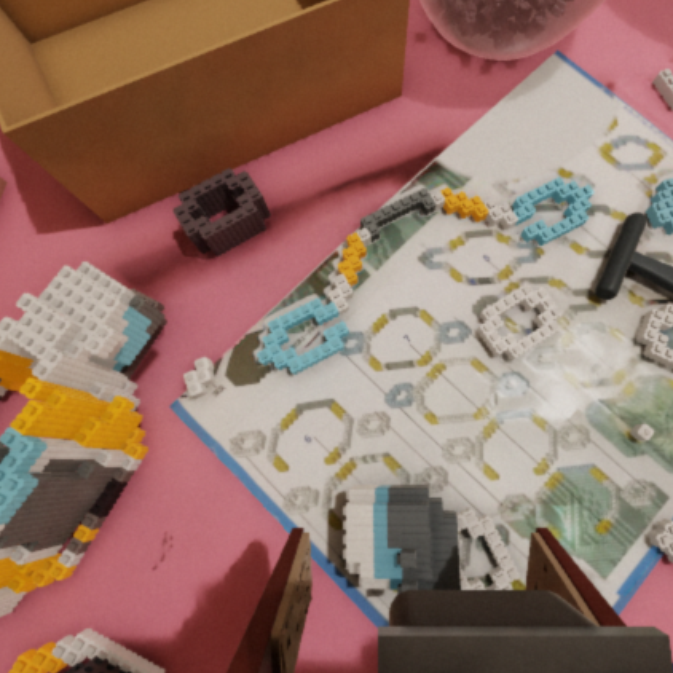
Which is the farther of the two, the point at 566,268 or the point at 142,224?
the point at 142,224

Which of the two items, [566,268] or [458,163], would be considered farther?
[458,163]

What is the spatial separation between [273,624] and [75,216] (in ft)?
0.769

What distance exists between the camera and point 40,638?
17.2cm

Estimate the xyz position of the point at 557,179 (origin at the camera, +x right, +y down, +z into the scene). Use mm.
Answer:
(121, -82, 207)

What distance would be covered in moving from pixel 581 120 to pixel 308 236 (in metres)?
0.172

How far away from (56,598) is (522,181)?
1.017 ft

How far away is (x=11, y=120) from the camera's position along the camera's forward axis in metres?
0.184

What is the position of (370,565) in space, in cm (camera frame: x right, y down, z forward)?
(1.5, 9.2, 14.3)

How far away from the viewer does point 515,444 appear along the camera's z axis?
0.174 metres

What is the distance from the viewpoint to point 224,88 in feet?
0.641

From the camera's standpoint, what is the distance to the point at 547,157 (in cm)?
22.0

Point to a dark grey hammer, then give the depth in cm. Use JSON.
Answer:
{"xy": [659, 273], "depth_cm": 18.4}

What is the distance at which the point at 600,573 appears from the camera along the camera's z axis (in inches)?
6.01

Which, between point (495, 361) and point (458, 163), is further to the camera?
point (458, 163)

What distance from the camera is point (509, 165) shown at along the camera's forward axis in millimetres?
221

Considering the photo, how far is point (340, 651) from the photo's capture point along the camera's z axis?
156mm

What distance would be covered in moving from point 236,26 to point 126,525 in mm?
286

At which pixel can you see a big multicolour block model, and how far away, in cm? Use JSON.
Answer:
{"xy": [21, 522], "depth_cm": 15.0}
